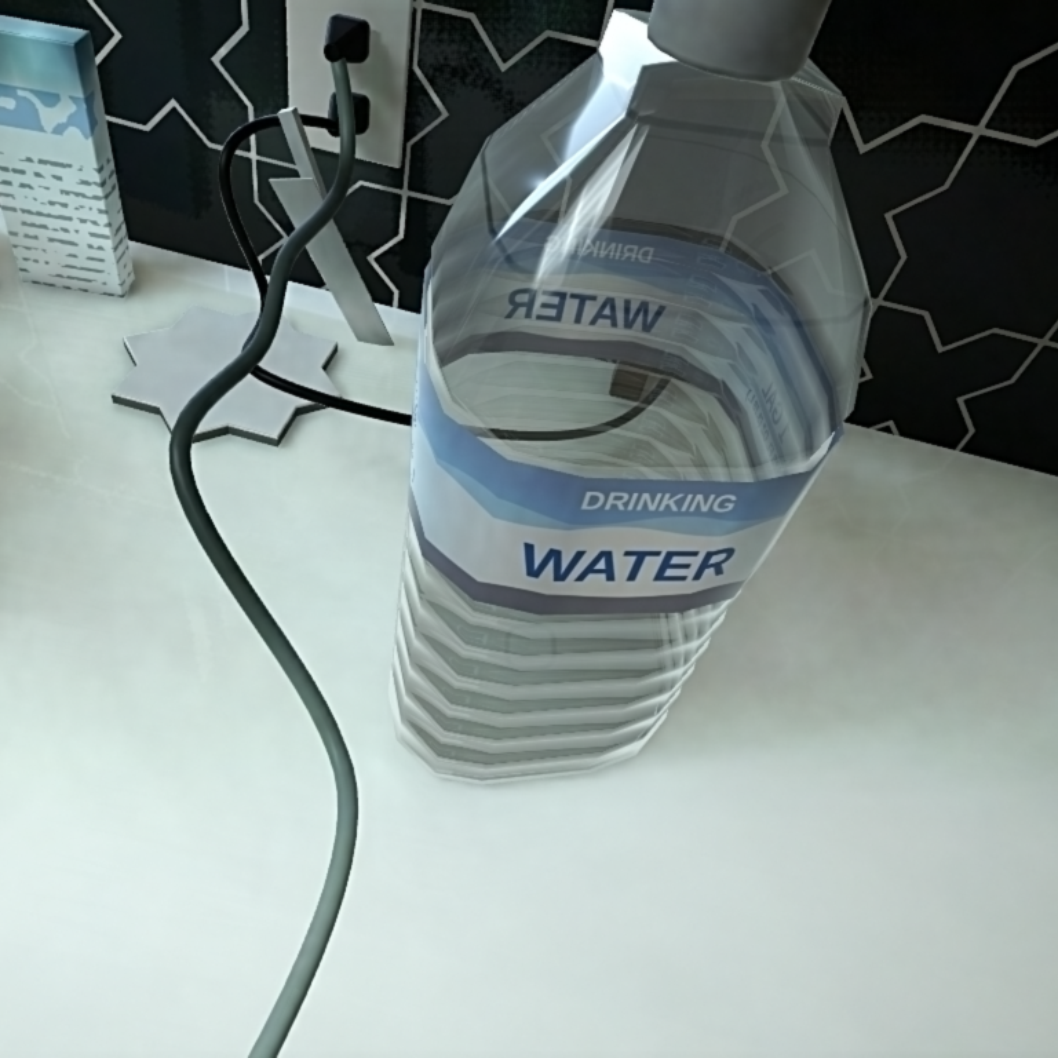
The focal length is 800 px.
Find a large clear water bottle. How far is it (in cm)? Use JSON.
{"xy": [620, 511], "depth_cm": 23.0}
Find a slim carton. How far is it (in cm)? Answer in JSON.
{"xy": [51, 244], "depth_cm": 53.5}
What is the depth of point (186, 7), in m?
0.486
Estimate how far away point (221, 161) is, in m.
0.396
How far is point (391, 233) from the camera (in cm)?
56.1
